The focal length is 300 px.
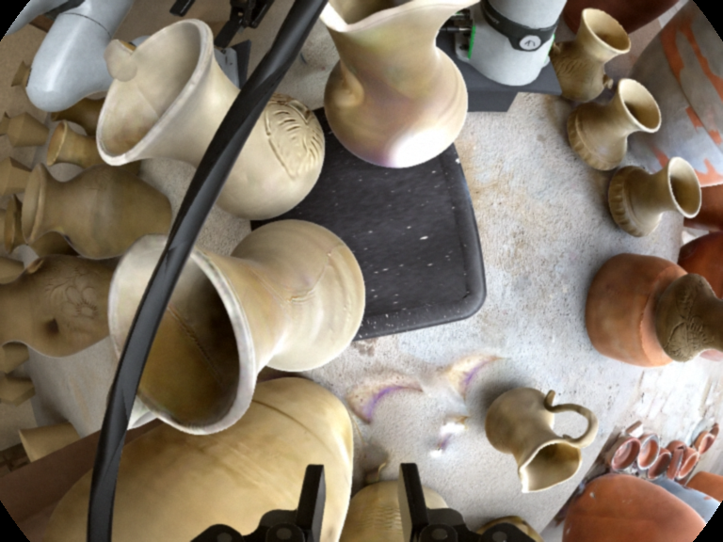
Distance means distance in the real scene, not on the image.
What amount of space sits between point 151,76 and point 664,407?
5.615 feet

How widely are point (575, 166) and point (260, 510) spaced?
0.882 meters

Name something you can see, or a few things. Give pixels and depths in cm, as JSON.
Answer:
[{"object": "tan carved jug", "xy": [178, 77], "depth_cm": 19.2}]

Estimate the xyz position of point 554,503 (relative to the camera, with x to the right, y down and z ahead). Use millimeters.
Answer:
(595, 720, 568)

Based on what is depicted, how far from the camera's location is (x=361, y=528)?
0.454 m

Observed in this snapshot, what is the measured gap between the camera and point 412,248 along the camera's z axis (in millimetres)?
355

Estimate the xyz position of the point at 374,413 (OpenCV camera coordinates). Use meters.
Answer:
(0.031, 0.348, 0.663)

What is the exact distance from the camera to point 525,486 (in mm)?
372

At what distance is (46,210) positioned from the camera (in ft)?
1.156

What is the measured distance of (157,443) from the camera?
0.273 m

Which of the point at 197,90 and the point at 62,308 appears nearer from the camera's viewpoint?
the point at 197,90

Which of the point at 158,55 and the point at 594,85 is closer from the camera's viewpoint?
the point at 158,55

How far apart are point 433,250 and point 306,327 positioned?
187 millimetres

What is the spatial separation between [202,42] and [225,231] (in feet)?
2.120

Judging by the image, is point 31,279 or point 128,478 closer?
point 128,478

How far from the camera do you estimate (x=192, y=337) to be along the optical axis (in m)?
0.197

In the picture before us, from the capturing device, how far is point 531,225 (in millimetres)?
584

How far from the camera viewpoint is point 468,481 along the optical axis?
2.038 ft
